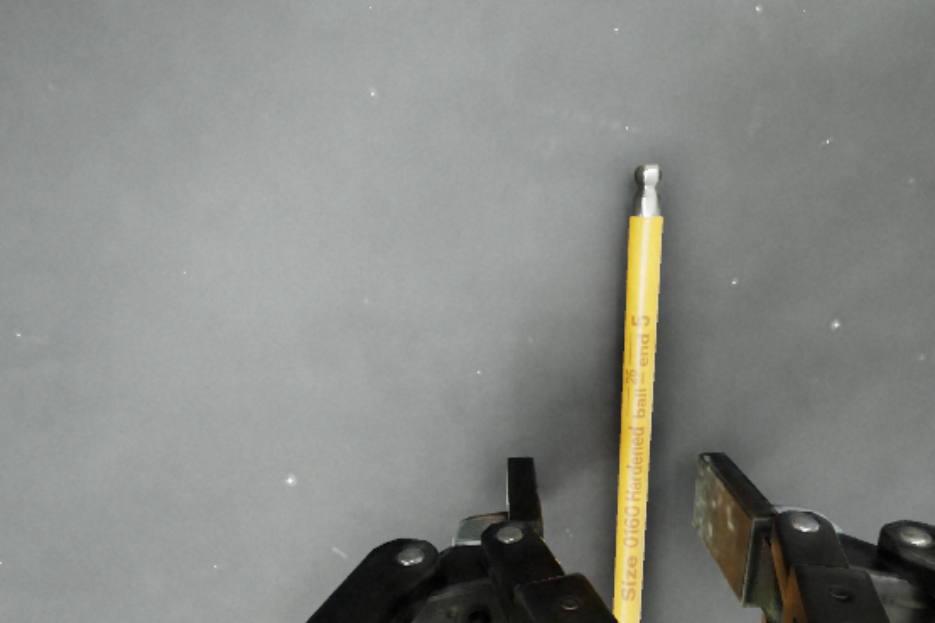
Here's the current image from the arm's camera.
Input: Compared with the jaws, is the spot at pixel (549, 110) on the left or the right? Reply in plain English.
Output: Relative to the gripper, the spot at pixel (549, 110) is on the left.
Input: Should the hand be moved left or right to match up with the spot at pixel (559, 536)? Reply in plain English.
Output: Relative to the gripper, the spot at pixel (559, 536) is on the left.
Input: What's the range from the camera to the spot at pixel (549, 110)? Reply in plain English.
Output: In camera coordinates, the spot at pixel (549, 110) has a depth of 15.0 cm.
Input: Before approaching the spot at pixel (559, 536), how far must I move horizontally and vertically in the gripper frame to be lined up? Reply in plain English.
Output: Aligning the claw with the spot at pixel (559, 536) in the gripper frame takes 1.3 cm to the left and 1.9 cm down.
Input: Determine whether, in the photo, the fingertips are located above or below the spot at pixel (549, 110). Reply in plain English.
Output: In the photo, the fingertips are below the spot at pixel (549, 110).
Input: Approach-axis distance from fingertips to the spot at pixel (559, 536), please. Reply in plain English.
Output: Along where the gripper points, the separation between its tips and the spot at pixel (559, 536) is 0.8 cm.
